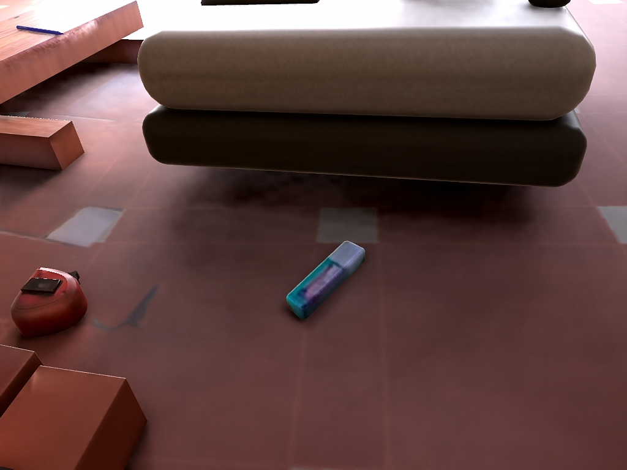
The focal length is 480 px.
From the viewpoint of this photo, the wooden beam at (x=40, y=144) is 67.3 cm away.
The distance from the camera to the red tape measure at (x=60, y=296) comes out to 43.9 cm.
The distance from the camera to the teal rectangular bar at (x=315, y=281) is 45.5 cm.
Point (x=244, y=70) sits 49.3 cm from the camera.
